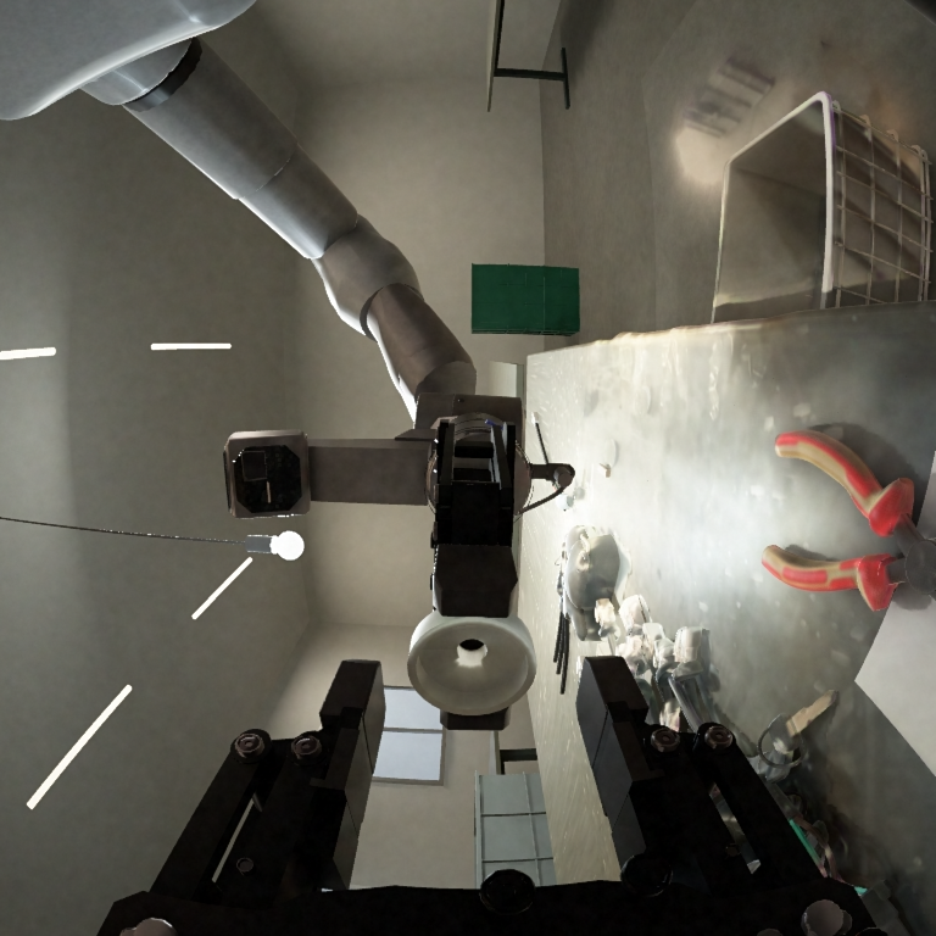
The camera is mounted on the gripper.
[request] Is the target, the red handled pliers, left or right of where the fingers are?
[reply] right
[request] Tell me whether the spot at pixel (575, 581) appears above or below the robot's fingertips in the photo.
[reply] above
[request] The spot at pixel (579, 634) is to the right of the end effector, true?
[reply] yes
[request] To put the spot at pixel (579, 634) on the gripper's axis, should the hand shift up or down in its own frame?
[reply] down
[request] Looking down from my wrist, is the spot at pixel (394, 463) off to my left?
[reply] yes
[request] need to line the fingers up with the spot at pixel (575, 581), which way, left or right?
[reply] right
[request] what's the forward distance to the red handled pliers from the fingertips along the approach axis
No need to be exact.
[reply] 1 inch
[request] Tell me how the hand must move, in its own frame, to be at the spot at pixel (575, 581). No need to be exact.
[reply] right by 5 inches; down by 7 inches; forward by 14 inches
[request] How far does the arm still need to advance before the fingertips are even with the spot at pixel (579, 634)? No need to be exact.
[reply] 14 inches
